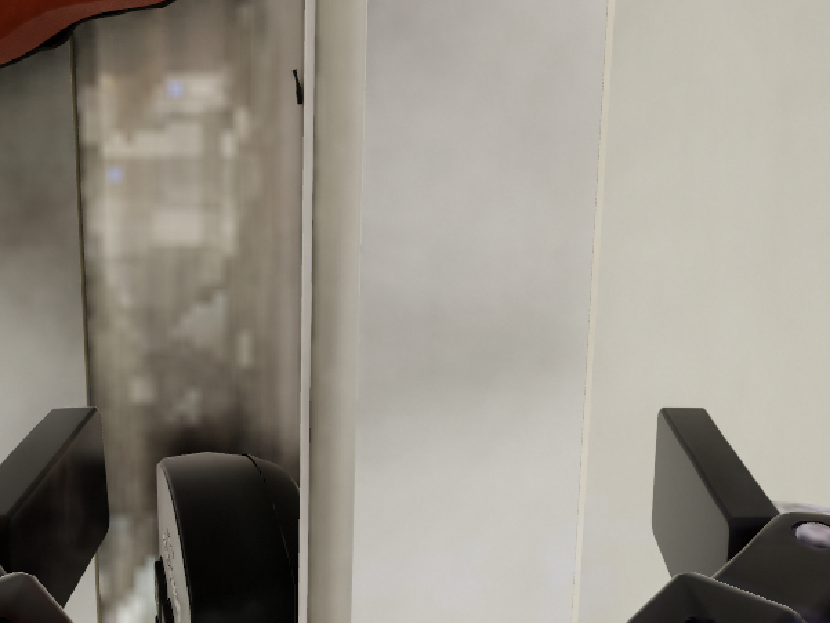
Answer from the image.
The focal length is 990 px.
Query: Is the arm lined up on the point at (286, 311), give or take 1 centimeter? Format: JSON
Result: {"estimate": false}
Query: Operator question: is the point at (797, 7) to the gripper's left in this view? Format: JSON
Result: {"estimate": false}
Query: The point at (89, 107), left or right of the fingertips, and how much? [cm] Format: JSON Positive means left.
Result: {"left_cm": 4.9}
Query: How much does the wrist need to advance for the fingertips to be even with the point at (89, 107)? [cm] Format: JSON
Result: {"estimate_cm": 1.1}
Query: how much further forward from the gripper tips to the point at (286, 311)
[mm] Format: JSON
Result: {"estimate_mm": 15}
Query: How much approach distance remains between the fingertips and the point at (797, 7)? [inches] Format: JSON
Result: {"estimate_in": 3.4}
